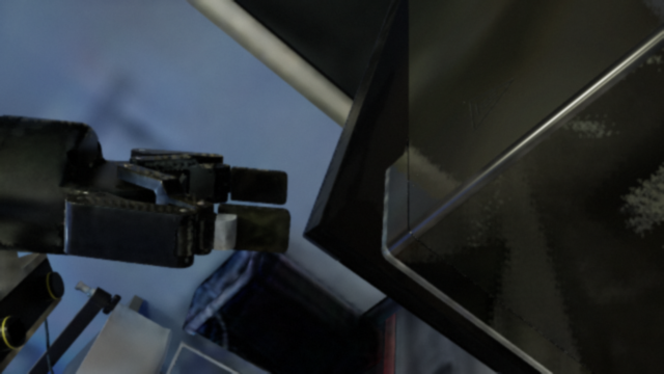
What distance is the surface at (647, 182) from the camera at? I need it in centimeters.
33.6 cm
Measure the surface at (359, 54) to the surface at (210, 150), straight line. I need it in centimeters.
135.5 cm
how far is it the surface at (372, 240) to the surface at (647, 182)
I need it in centimeters.
26.6 cm
In this image, is the surface at (210, 150) over 100 cm away from the camera? Write 1 for yes and 0 for no.
1
Of the two, the surface at (358, 187) and the surface at (359, 54), which one is farther back?
the surface at (359, 54)
Let me know whether the surface at (51, 294) is farther from the camera than 20 cm. Write 1 for yes and 0 for no.
1
What's the front-to-back distance from the surface at (251, 234) to the surface at (372, 240), relative to the camera? I need it in centimeters.
25.9 cm
Between the surface at (51, 294) and the surface at (358, 187), what's the distance? I need it in centimeters.
29.6 cm
